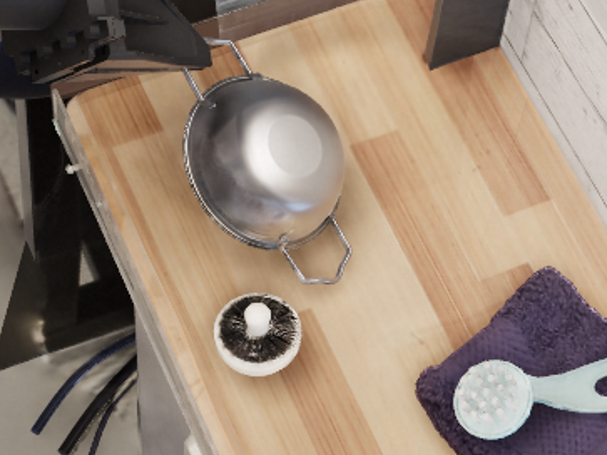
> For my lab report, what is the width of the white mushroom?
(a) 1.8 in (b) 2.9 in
a
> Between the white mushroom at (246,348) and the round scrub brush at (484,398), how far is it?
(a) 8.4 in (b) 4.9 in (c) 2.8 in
b
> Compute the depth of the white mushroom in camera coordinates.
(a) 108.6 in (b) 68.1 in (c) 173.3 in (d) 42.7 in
d
